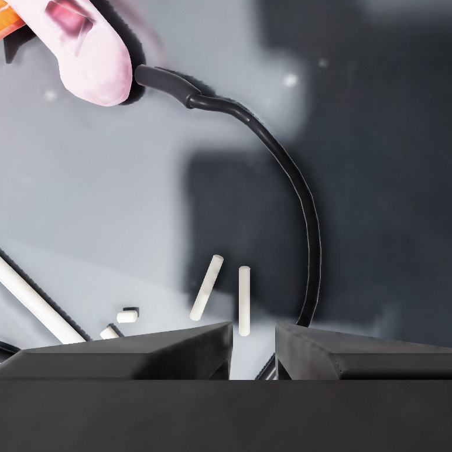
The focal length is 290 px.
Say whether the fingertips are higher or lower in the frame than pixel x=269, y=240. In the frame, the fingertips appear lower than pixel x=269, y=240.
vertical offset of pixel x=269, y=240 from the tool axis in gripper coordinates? It's 3.3 centimeters up.
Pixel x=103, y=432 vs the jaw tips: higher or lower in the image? Pixel x=103, y=432 is lower in the image.
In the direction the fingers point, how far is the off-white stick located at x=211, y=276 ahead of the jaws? Around 1.6 centimeters forward.
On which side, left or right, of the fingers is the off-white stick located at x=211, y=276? Easy: left.
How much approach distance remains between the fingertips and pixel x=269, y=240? Something like 2.1 centimeters.
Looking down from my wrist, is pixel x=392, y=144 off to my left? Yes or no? no
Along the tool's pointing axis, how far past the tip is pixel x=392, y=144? I'd say 2.0 centimeters.
